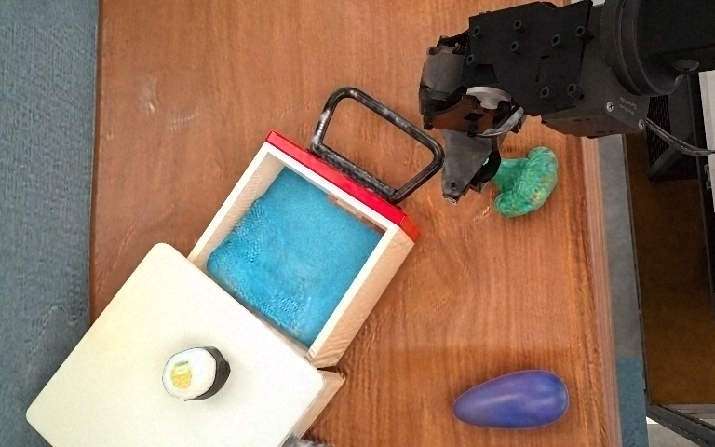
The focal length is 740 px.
The spot at x=37, y=212 — depth? 0.552 m
i need the depth for the green toy broccoli seen at x=516, y=198 0.534 m
The spot at x=711, y=378 and the drawer seen at x=370, y=193: which of them is farther from the lens? The spot at x=711, y=378
Depth check: is the spot at x=620, y=320 in front of the spot at x=195, y=277 from the camera's point of view? Return a boolean. False
So how far is the drawer seen at x=370, y=193 from the toy eggplant seen at x=519, y=399? 0.170 m
